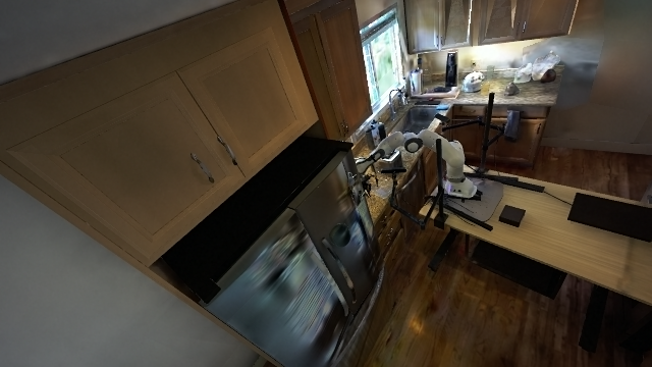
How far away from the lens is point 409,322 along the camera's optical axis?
2.13 metres

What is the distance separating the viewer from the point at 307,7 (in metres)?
1.43

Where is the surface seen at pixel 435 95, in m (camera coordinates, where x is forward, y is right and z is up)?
(3.020, 1.347, 1.084)

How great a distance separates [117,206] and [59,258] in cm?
71.8

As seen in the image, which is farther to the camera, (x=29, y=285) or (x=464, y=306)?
(x=464, y=306)

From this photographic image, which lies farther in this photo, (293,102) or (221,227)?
(293,102)

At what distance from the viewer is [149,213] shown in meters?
0.77

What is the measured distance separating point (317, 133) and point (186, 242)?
81.8 centimetres

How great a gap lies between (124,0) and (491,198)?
2.16 m

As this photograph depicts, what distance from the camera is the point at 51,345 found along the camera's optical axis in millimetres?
1101

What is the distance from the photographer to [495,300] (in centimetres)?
206.6

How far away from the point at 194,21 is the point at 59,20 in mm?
662

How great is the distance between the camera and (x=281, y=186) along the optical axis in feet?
3.68

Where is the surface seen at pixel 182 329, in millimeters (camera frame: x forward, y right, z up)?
(1564, -912, -931)

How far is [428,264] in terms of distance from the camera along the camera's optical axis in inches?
96.98

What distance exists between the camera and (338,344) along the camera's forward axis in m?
1.52

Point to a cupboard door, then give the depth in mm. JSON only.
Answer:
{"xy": [338, 52], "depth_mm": 1672}

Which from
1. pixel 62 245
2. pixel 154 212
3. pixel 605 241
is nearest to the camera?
pixel 154 212

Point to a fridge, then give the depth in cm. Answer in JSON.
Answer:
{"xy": [336, 213], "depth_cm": 122.8}
